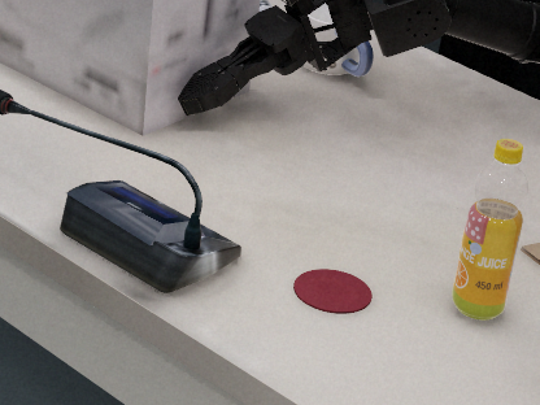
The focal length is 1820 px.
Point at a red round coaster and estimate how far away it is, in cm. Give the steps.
Position in the image: (322, 291)
Edges: (293, 284), (372, 297)
Size in the image = √((372 − 293)² + (297 − 284)²) = 80 px
Physical size ≈ 9.1 cm
Depth = focal length × physical size / size in the image = 1820 × 9.1 / 80 = 207.0 cm
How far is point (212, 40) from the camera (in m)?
2.42
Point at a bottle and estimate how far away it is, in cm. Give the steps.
Position in the image: (490, 216)
Edges: (463, 233), (517, 244)
Size in the image = √((517 − 463)² + (244 − 233)²) = 55 px
Physical size ≈ 6.0 cm
Depth = focal length × physical size / size in the image = 1820 × 6.0 / 55 = 198.5 cm
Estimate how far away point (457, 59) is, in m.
2.98
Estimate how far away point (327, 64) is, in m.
2.44
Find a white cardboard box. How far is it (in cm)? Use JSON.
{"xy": [182, 24], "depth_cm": 235.5}
